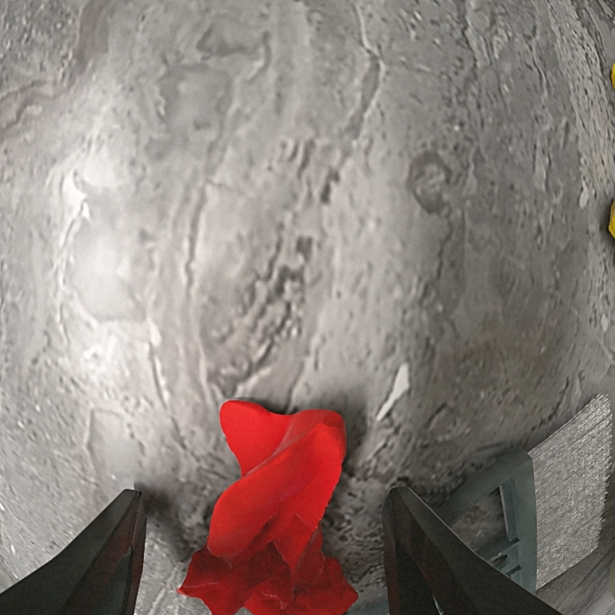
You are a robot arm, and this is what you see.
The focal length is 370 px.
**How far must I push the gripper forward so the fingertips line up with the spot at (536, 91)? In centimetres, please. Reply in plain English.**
Moving straight along its axis, the tool tip reaches the level of the spot at (536, 91) after 2.4 cm.

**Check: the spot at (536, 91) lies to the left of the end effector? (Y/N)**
N

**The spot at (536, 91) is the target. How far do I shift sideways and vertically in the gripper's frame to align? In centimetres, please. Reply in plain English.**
In gripper coordinates, pointing the fingers straight at the spot at (536, 91) calls for a shift of 7.2 cm right and 11.4 cm up.

